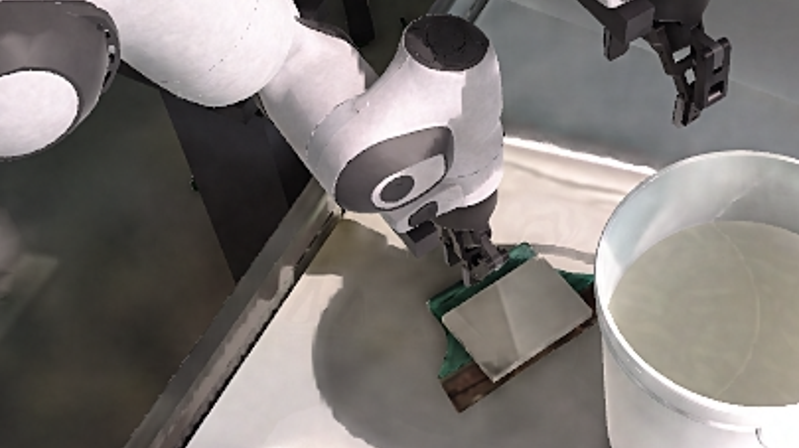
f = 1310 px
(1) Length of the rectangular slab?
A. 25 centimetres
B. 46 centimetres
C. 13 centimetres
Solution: C.
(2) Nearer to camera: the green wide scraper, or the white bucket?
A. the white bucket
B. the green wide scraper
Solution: A.
